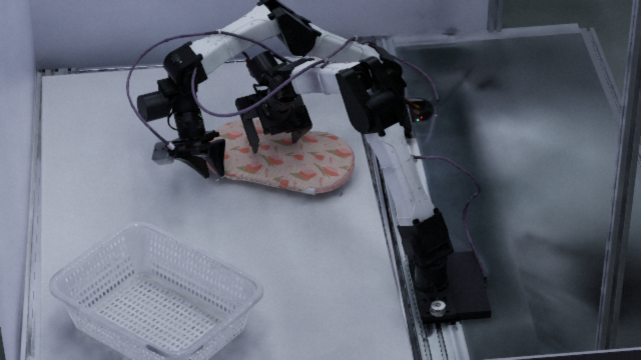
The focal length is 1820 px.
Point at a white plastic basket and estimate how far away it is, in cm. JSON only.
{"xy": [90, 314], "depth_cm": 336.8}
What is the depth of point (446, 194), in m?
3.816
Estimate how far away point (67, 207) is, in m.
3.796
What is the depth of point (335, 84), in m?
3.487
